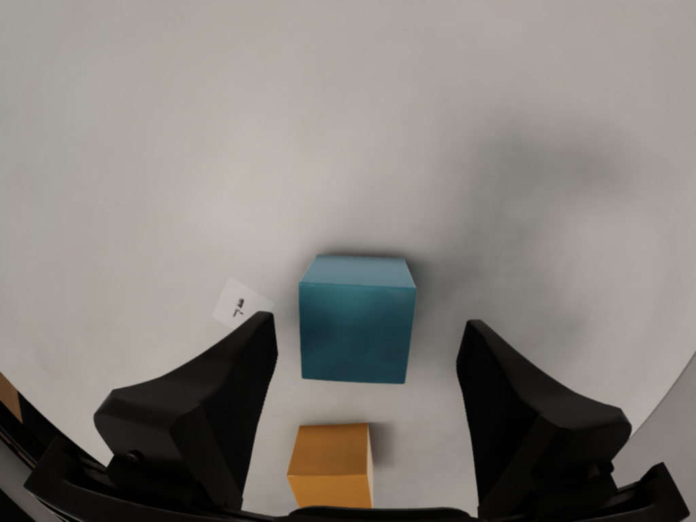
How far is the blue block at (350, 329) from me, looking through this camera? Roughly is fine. 12 cm
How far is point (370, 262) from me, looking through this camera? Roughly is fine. 14 cm
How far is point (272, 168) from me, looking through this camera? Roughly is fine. 14 cm
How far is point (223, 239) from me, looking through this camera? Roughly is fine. 15 cm
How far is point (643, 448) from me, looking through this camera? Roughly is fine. 16 cm
